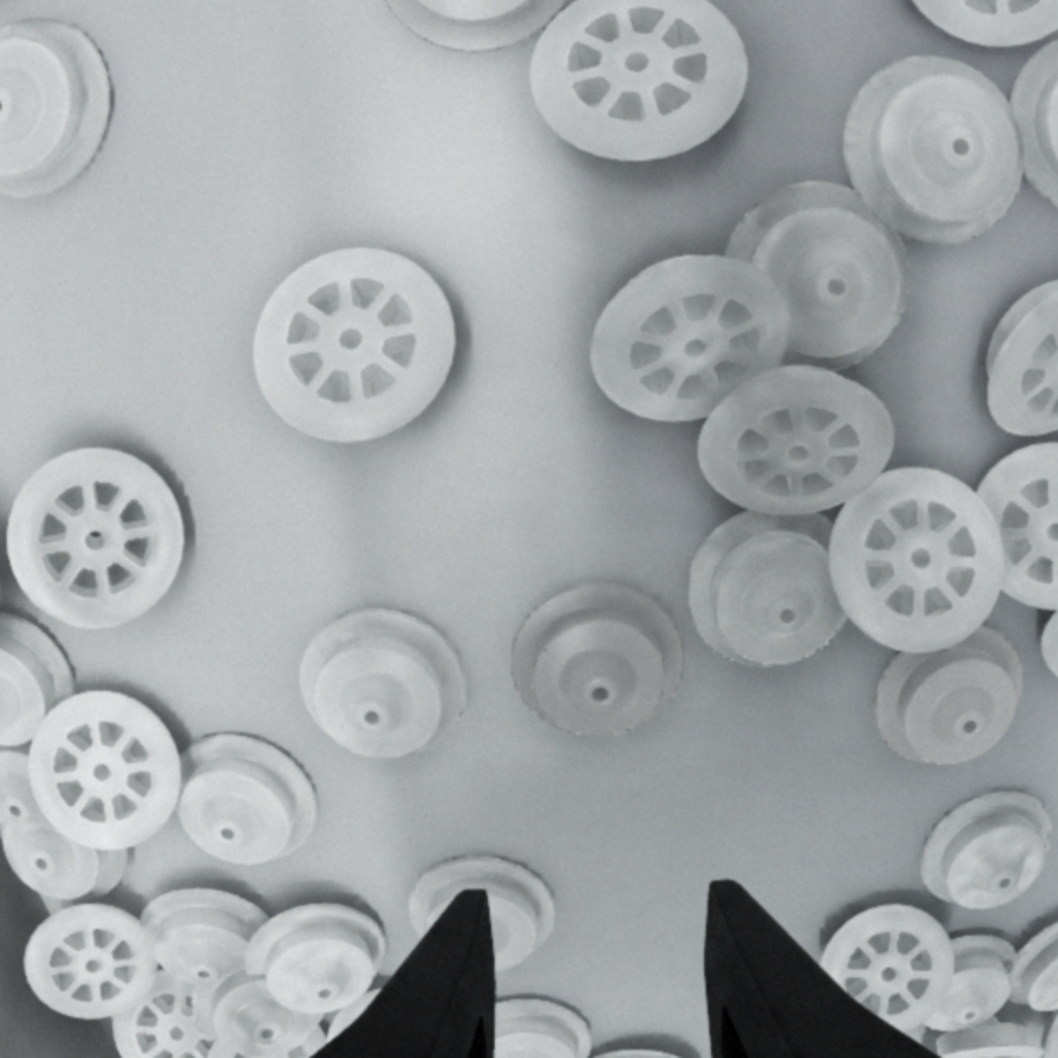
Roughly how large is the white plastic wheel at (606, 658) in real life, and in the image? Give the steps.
Actual size ~ 2.8 cm
Opposite edges: (509, 658), (683, 658)
Apparent size = 683 - 509 = 174 px
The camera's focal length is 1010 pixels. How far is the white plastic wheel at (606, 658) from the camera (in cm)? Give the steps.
Depth = focal length * actual size / apparent size = 1010 * 2.8 / 174 = 16.3 cm
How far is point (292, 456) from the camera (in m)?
0.152
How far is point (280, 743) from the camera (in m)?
0.173
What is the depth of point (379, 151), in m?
0.133
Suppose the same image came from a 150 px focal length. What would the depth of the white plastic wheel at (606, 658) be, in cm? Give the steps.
Depth = focal length * actual size / apparent size = 150 * 2.8 / 174 = 2.4 cm
